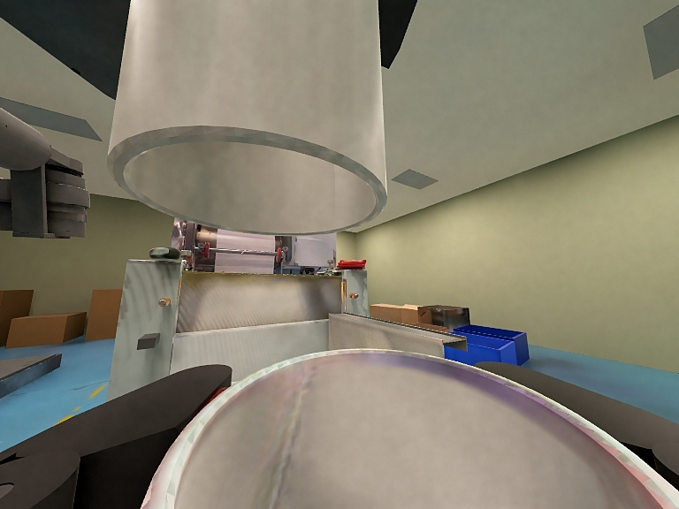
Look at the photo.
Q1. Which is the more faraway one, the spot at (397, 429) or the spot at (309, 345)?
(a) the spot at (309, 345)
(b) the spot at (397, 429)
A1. a

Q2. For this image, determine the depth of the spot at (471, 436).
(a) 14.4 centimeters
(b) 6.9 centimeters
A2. b

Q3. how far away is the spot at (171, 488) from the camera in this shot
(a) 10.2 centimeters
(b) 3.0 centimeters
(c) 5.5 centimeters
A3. b

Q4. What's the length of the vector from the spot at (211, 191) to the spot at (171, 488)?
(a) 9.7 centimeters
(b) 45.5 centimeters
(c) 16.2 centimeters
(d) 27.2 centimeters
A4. a

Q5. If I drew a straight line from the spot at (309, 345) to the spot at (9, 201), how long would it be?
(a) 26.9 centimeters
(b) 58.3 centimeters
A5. b

